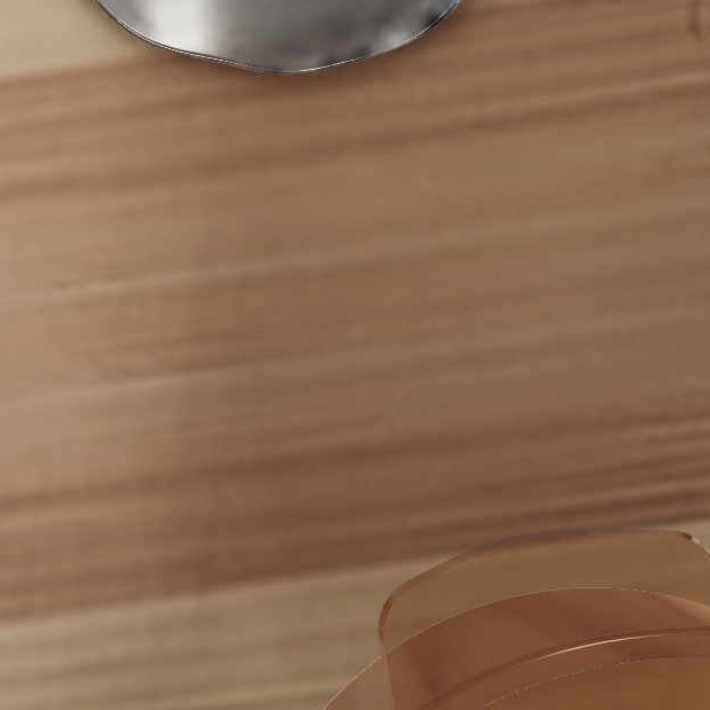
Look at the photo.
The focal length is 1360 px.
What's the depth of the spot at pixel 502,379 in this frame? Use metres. ~0.156 m.
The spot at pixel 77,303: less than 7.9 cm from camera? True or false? False.
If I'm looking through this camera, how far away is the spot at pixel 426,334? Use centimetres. ~15.5 cm.
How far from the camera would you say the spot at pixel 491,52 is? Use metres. ~0.154 m.
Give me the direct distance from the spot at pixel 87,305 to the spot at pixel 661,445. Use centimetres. ~6.6 cm.
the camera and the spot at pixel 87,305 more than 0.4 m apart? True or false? False.
